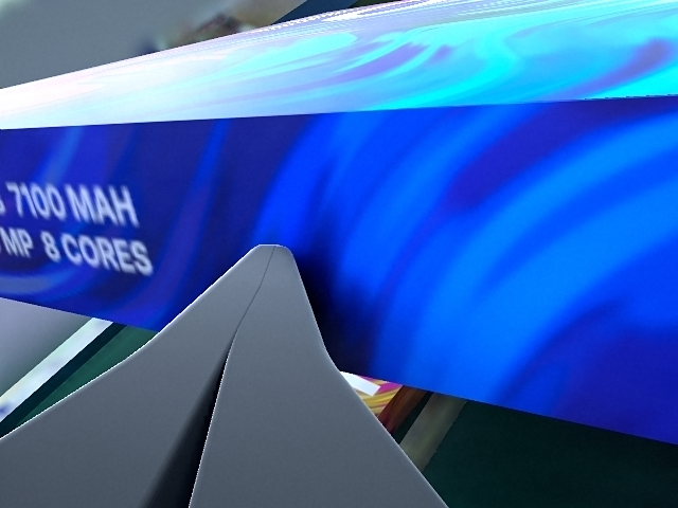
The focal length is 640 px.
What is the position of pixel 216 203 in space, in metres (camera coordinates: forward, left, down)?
(0.088, 0.017, -0.007)

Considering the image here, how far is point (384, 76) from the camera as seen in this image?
90 millimetres

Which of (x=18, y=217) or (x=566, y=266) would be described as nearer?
(x=566, y=266)

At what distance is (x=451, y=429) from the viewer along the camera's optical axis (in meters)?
0.542

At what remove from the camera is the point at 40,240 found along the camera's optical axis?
0.385ft

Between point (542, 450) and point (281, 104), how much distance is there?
19.03 inches

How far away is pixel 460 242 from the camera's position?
2.73 inches

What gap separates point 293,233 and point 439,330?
0.022 m

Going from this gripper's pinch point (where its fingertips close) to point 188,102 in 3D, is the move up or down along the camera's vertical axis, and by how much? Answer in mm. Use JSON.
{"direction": "up", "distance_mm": 28}

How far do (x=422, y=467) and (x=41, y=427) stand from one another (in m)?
0.516

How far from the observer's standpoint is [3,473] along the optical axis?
3.5 centimetres

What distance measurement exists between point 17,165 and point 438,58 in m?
0.073

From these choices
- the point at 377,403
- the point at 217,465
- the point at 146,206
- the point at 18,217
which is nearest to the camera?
the point at 217,465

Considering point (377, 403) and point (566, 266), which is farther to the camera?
point (377, 403)

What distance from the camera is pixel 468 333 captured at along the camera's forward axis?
7.4 cm

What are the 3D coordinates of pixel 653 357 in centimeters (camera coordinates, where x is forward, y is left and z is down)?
(6.3, -3.1, 1.0)

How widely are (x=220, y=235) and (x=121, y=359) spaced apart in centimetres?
73.6

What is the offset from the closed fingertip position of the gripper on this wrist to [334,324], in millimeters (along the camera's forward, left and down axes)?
(-1, -8, 5)

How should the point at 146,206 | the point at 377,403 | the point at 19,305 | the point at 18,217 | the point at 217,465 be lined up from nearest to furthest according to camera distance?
the point at 217,465, the point at 146,206, the point at 18,217, the point at 377,403, the point at 19,305

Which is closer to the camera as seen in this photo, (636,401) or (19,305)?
(636,401)

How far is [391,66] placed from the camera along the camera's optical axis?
0.099 meters

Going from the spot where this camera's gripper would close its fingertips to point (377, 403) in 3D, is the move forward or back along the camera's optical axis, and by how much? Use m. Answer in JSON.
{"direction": "forward", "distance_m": 0.470}

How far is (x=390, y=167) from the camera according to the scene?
0.230ft

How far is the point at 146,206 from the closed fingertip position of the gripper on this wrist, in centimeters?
2.5

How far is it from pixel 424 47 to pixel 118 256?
0.213ft

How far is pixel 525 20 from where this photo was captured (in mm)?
129

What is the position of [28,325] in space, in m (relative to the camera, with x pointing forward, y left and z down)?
(0.870, 0.421, 0.097)
